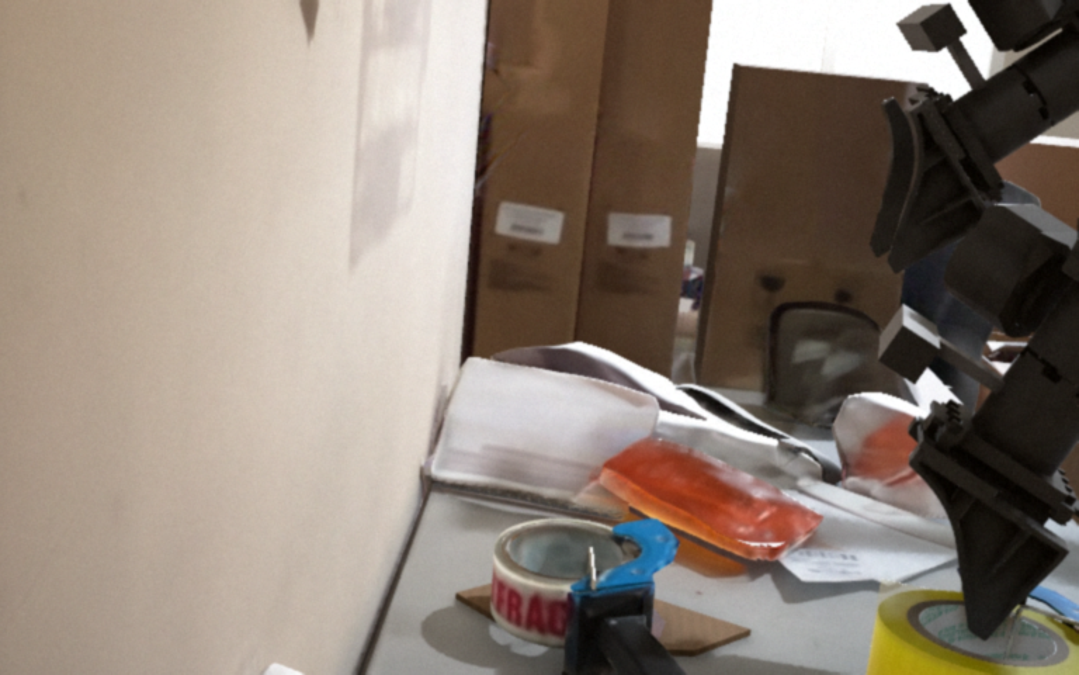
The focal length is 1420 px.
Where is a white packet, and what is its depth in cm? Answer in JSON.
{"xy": [514, 405], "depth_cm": 124.0}
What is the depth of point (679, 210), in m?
1.484
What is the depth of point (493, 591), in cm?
92.2
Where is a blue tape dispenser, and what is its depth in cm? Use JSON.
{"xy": [604, 622], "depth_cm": 86.5}
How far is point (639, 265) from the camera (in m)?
1.494
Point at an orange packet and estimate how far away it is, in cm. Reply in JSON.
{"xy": [739, 529], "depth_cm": 107.3}
